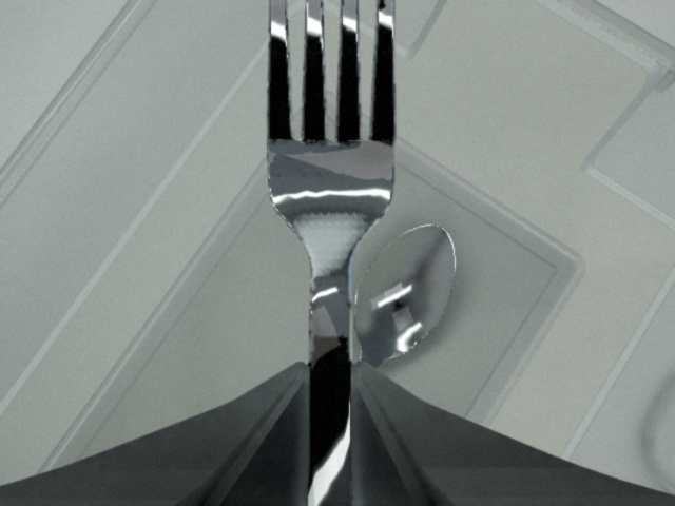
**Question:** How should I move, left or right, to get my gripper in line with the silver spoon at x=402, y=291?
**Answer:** right

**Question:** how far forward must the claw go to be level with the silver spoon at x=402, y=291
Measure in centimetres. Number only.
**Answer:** 12.0

